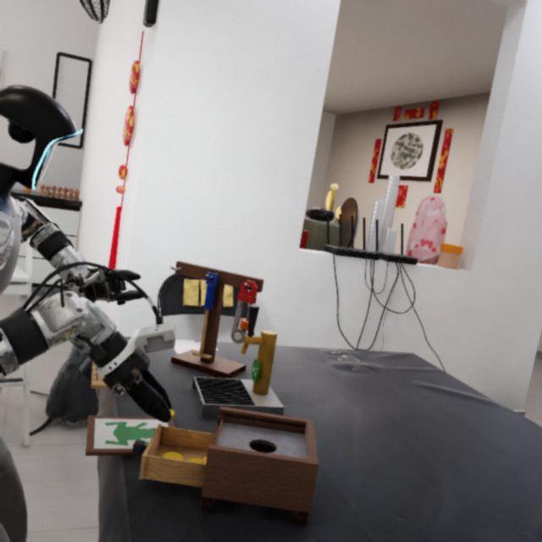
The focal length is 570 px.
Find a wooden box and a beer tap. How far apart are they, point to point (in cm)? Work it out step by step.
Wooden box: pixel (278, 468), depth ≈ 73.1 cm
Beer tap: pixel (260, 402), depth ≈ 108.1 cm
Gap across the image ≈ 3.0 cm
Depth gap = 108.1 - 73.1 = 35.0 cm
Total distance = √(gap across the image² + depth gap²) = √(3.0² + 35.0²) = 35.1 cm
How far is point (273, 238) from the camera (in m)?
2.764
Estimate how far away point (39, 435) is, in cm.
245.5
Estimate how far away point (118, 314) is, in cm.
261.2
